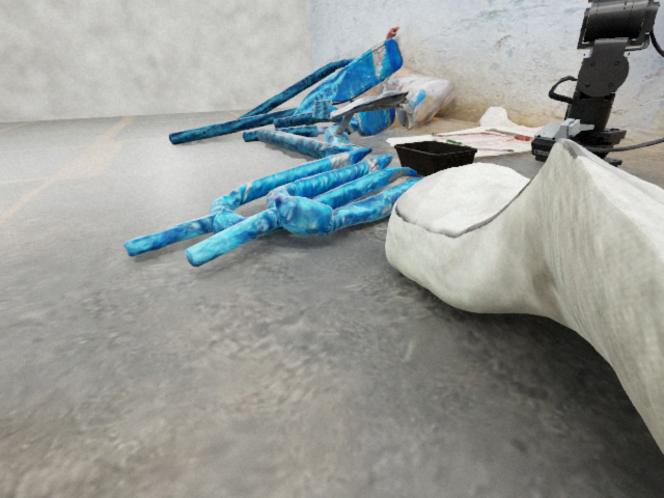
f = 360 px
<question>Is the blue wrapped bicycle fork located at (280, 204) farther from the camera than the spot at (593, 377), or is it the other way around?</question>
<answer>blue wrapped bicycle fork located at (280, 204)</answer>
<question>Looking at this photo, what's the depth of the woven white sack located at (577, 273) (inches)?</question>
<answer>7.7</answer>
<question>How much distance separates the camera from the spot at (242, 275) (inches)?</question>
<answer>17.9</answer>
<question>distance from camera to the spot at (330, 292) (inches)?</question>
<answer>16.3</answer>
